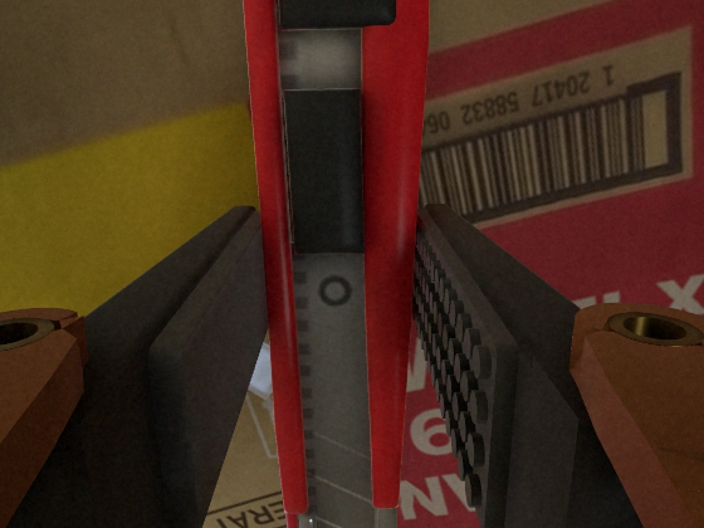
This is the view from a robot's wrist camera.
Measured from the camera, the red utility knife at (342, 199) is 91 mm away.
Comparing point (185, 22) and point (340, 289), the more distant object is point (185, 22).
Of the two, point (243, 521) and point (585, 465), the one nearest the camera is point (585, 465).
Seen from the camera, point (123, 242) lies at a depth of 159 mm.
